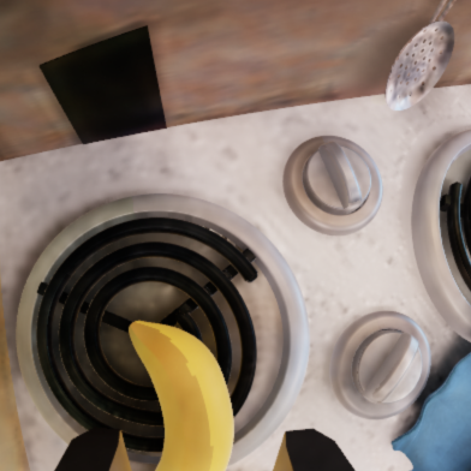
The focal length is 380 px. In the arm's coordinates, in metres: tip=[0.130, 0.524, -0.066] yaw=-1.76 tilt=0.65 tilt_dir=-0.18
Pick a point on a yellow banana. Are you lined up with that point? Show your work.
Yellow banana: at (178, 369)
Spot straight below the gripper: (203, 430)
Offset right in the image ≈ -0.008 m
Offset up in the image ≈ 0.022 m
Image right, in the arm's axes = (cos(yaw), sin(yaw)) = (cos(-1.76), sin(-1.76)) = (-0.188, -0.982)
Image up, in the arm's axes = (-sin(yaw), cos(yaw)) = (0.982, -0.188)
Move = offset right × image right + offset up × image up = -0.008 × (-0.188, -0.982) + 0.022 × (0.982, -0.188) = (0.023, 0.004) m
Target = tip + move = (0.130, 0.524) + (0.023, 0.004) = (0.153, 0.528) m
Distance to move = √(0.023² + 0.004²) = 0.023 m
Lined up (within 0.02 m)? 0.023 ≥ 0.02, so no
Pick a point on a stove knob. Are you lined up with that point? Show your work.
Stove knob: at (392, 365)
Spot straight below the gripper: (203, 430)
Offset right in the image ≈ 0.082 m
Offset up in the image ≈ 0.014 m
Image right, in the arm's axes = (cos(yaw), sin(yaw)) = (cos(-1.76), sin(-1.76)) = (-0.188, -0.982)
Image up, in the arm's axes = (-sin(yaw), cos(yaw)) = (0.982, -0.188)
Move = offset right × image right + offset up × image up = 0.082 × (-0.188, -0.982) + 0.014 × (0.982, -0.188) = (-0.002, -0.083) m
Target = tip + move = (0.130, 0.524) + (-0.002, -0.083) = (0.128, 0.441) m
Distance to move = √((-0.002)² + (-0.083)²) = 0.083 m
Lined up (within 0.02 m)? 0.083 ≥ 0.02, so no
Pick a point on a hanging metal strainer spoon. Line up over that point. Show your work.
Hanging metal strainer spoon: at (434, 76)
Spot straight below the gripper: (203, 430)
Offset right in the image ≈ 0.123 m
Offset up in the image ≈ 0.153 m
Image right, in the arm's axes = (cos(yaw), sin(yaw)) = (cos(-1.76), sin(-1.76)) = (-0.188, -0.982)
Image up, in the arm's axes = (-sin(yaw), cos(yaw)) = (0.982, -0.188)
Move = offset right × image right + offset up × image up = 0.123 × (-0.188, -0.982) + 0.153 × (0.982, -0.188) = (0.127, -0.150) m
Target = tip + move = (0.130, 0.524) + (0.127, -0.150) = (0.257, 0.374) m
Distance to move = √(0.127² + (-0.150)²) = 0.197 m
Lined up before moving (within 0.02 m)? 0.197 ≥ 0.02, so no
